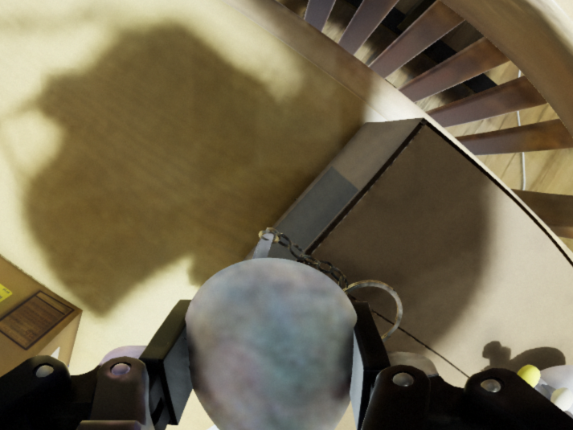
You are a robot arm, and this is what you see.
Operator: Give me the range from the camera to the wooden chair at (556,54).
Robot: ~18.3 centimetres
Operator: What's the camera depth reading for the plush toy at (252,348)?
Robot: ~9.3 centimetres
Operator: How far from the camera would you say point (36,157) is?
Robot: ~29.5 centimetres
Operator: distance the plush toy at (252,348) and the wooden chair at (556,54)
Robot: ~23.5 centimetres
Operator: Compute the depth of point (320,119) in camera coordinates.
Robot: ~28.0 centimetres
